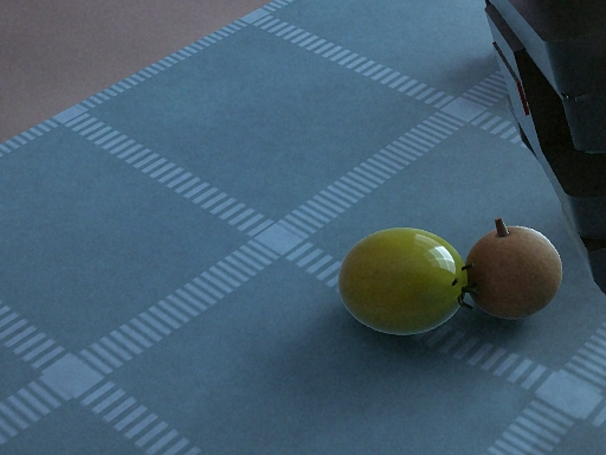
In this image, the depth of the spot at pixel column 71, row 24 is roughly 169 cm.
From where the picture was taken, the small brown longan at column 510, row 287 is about 30 cm away.
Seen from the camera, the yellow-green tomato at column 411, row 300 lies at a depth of 30 cm.
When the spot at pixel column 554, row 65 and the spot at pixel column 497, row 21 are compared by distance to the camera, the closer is the spot at pixel column 554, row 65.
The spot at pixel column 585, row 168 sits 14 cm from the camera.
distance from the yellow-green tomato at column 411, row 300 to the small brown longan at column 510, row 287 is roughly 3 cm
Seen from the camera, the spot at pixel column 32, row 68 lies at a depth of 159 cm.
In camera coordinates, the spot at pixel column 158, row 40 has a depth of 164 cm.
